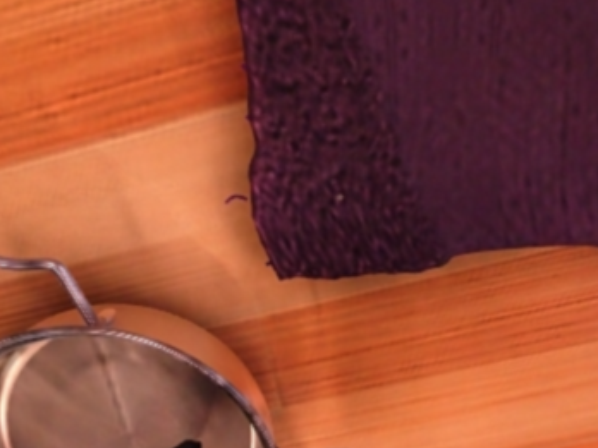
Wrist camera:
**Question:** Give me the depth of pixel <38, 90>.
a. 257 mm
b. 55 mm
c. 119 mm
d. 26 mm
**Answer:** c

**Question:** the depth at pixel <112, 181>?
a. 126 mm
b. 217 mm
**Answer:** a

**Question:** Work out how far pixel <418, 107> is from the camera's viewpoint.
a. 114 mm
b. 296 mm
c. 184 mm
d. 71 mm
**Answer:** a

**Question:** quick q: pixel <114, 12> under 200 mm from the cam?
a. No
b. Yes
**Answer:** b

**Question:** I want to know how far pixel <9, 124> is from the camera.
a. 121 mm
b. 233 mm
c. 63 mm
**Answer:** a

